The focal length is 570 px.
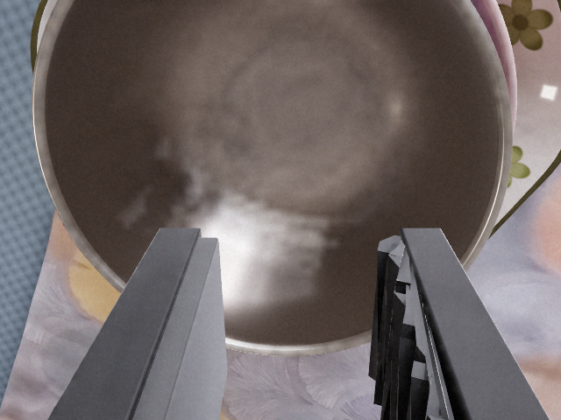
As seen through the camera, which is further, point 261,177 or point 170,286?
point 261,177

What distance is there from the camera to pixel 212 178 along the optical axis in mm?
206

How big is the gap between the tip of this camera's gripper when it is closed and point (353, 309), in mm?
83

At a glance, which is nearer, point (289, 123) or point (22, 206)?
point (289, 123)

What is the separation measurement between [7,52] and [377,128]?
0.639 ft

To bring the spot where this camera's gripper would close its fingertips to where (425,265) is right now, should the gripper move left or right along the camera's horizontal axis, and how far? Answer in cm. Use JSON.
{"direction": "right", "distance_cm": 1.7}

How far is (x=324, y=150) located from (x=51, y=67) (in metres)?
0.09

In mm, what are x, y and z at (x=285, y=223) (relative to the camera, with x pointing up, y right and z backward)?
(-5, 2, -206)

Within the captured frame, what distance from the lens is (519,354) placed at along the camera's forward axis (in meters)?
0.30

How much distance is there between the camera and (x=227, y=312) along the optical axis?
0.18 metres

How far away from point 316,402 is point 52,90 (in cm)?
24.6

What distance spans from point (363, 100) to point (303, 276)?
0.206 ft

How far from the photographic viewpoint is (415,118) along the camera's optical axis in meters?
0.18

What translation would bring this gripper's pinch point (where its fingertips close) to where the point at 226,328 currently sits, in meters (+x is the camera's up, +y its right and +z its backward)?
(-0.020, -0.020, -0.081)

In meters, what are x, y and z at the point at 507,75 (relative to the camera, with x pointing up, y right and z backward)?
(0.039, 0.066, -0.165)

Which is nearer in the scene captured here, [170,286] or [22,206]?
[170,286]

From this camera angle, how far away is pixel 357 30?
179 mm

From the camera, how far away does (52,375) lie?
358 millimetres

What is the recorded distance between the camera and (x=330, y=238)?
0.20 metres

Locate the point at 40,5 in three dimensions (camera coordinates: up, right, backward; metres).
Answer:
(0.077, -0.090, -0.218)

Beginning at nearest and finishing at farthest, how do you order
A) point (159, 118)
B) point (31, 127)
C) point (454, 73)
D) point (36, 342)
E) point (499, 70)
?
point (499, 70)
point (454, 73)
point (159, 118)
point (31, 127)
point (36, 342)

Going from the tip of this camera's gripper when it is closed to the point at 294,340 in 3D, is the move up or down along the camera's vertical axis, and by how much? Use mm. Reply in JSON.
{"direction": "down", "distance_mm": 23}

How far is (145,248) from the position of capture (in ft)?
0.61

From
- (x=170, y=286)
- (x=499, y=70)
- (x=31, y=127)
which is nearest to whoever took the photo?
(x=170, y=286)

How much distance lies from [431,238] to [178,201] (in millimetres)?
127

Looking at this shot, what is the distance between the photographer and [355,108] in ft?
0.64
